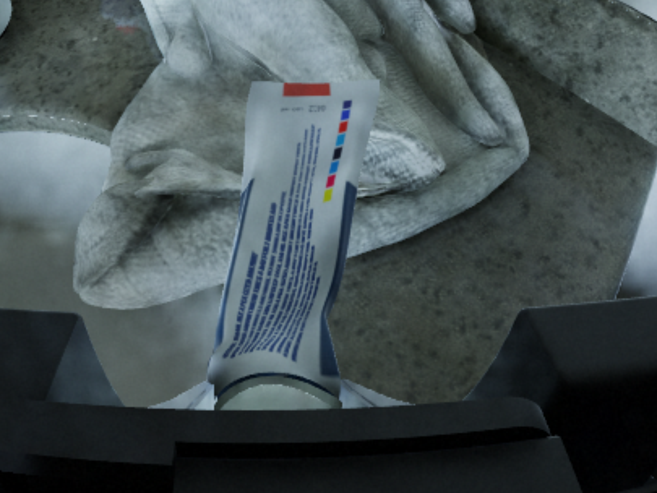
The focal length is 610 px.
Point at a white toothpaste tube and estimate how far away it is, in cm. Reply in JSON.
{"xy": [294, 338], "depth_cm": 15.6}
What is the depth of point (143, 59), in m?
0.41
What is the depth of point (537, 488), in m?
0.04
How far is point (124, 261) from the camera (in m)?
0.32
